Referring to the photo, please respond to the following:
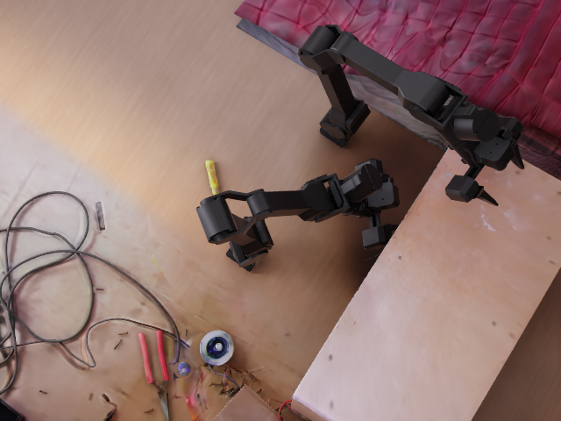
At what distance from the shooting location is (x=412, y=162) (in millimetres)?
2267

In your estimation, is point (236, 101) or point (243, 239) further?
point (236, 101)

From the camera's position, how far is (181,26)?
2.343 m

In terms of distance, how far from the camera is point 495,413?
2132 mm

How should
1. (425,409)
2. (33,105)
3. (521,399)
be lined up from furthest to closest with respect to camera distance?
(33,105) > (521,399) > (425,409)

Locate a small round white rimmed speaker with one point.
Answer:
(216,346)

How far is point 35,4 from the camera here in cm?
234.9

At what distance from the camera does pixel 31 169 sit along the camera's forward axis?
2.255 m

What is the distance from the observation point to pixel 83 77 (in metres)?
2.309

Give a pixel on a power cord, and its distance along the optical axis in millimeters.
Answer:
[12, 317], 2158 millimeters

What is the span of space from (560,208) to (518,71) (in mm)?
452

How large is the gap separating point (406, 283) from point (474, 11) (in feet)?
2.462

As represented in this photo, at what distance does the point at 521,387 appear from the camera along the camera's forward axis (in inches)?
84.51

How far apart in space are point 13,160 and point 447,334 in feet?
3.410

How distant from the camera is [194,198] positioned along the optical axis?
2242 mm

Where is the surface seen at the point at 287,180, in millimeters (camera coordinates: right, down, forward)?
(17, -68, 2254)

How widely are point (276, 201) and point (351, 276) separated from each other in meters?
0.406

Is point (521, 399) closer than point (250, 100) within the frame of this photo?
Yes

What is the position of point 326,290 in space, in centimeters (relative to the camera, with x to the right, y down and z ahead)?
(10.0, 17.5, 219.4)
